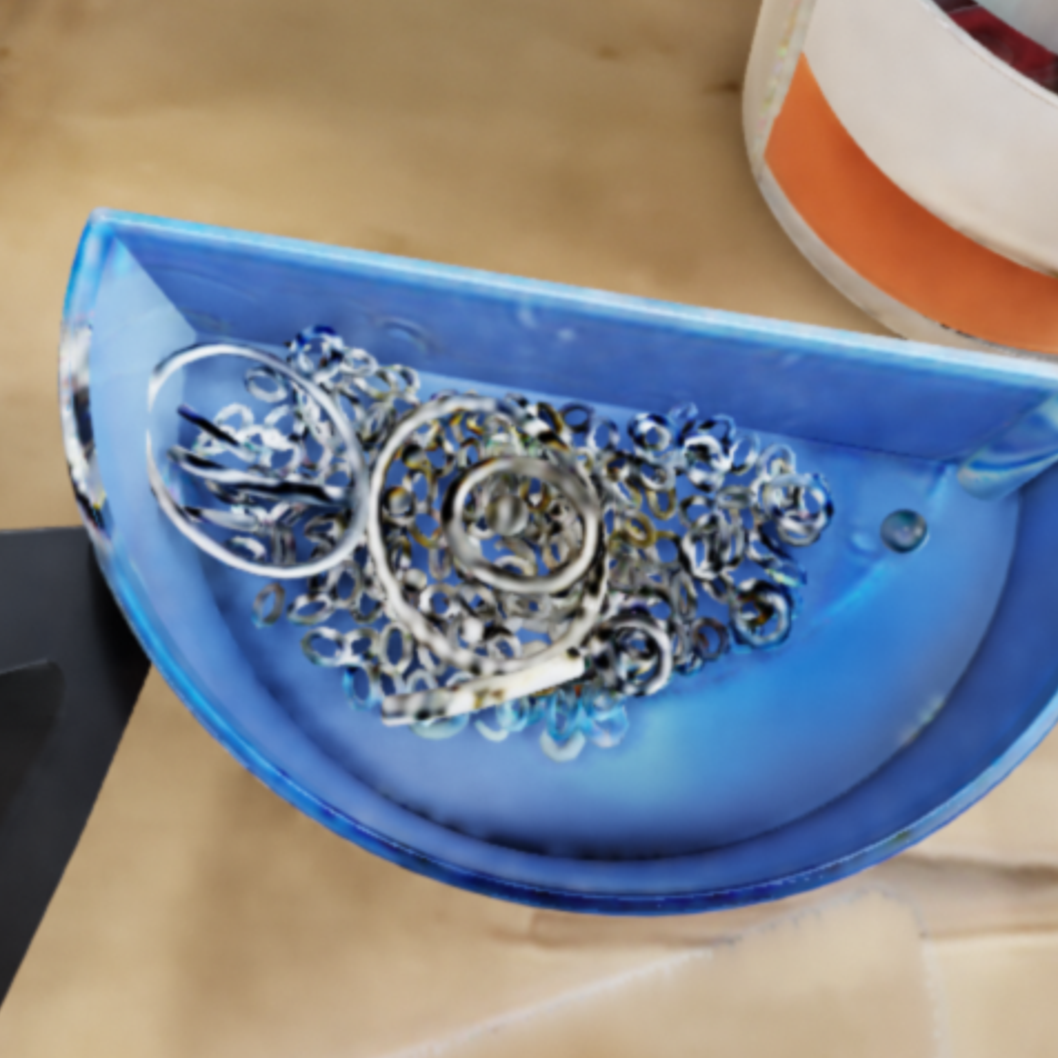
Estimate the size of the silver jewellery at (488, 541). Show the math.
Actual span ~ 3.0 cm
Edges: (440, 398), (531, 668)
Span in the image = sqrt((531 - 440)**2 + (668 - 398)**2) = 285 px
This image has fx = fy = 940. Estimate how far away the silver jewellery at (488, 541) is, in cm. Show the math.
Distance from the camera = focal length * actual span / span in the image = 940 * 3.0 / 285 = 9.9 cm
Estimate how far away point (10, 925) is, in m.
0.067
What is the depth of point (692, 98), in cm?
16.7
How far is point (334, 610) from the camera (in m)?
0.096
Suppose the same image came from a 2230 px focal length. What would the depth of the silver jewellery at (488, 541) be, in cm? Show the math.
Distance from the camera = focal length * actual span / span in the image = 2230 * 3.0 / 285 = 23.5 cm
